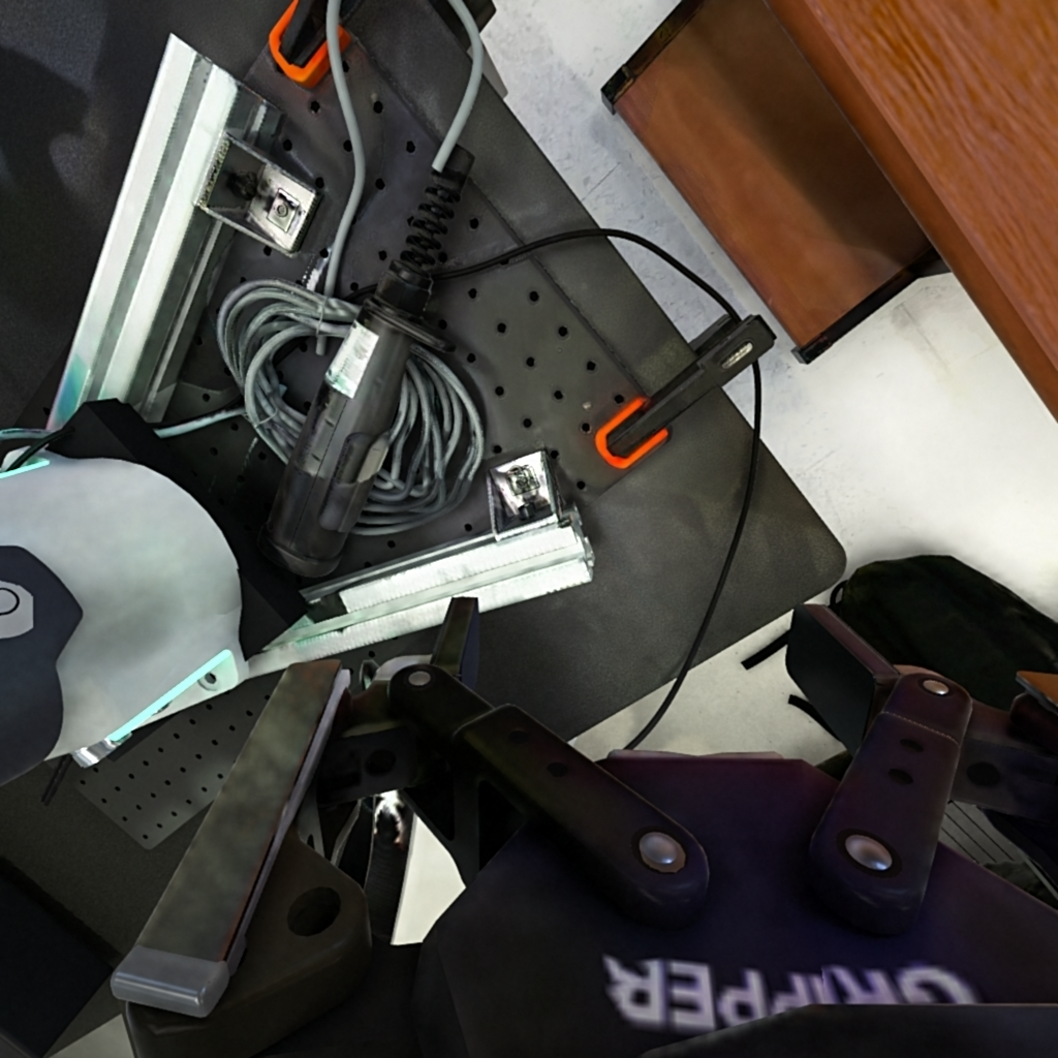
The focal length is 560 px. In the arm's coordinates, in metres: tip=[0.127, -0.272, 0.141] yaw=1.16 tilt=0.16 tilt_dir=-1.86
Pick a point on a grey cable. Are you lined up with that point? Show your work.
Grey cable: at (273, 429)
Going straight down, the gripper lands at: (625, 469)
Gap right in the picture ≈ -0.213 m
Gap up in the picture ≈ 0.022 m
Picture right, in the arm's axes = (cos(yaw), sin(yaw)) = (cos(1.16), sin(1.16)) = (0.399, 0.917)
Picture up, in the arm's axes = (-sin(yaw), cos(yaw)) = (-0.917, 0.399)
Move = gap right · picture right + gap up · picture up = -0.213 · (0.399, 0.917) + 0.022 · (-0.917, 0.399) = (-0.105, -0.187) m
Target = tip + move = (0.127, -0.272) + (-0.105, -0.187) = (0.022, -0.459) m
Distance to move = √((-0.105)² + (-0.187)²) = 0.214 m
Lined up (within 0.02 m)? 0.214 ≥ 0.02, so no
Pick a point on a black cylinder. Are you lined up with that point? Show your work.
Black cylinder: at (335, 468)
Going straight down, the gripper lands at: (625, 469)
Gap right in the picture ≈ -0.167 m
Gap up in the picture ≈ 0.003 m
Picture right, in the arm's axes = (cos(yaw), sin(yaw)) = (cos(1.16), sin(1.16)) = (0.399, 0.917)
Picture up, in the arm's axes = (-sin(yaw), cos(yaw)) = (-0.917, 0.399)
Move = gap right · picture right + gap up · picture up = -0.167 · (0.399, 0.917) + 0.003 · (-0.917, 0.399) = (-0.069, -0.152) m
Target = tip + move = (0.127, -0.272) + (-0.069, -0.152) = (0.058, -0.424) m
Distance to move = √((-0.069)² + (-0.152)²) = 0.167 m
Lined up (within 0.02 m)? 0.167 ≥ 0.02, so no
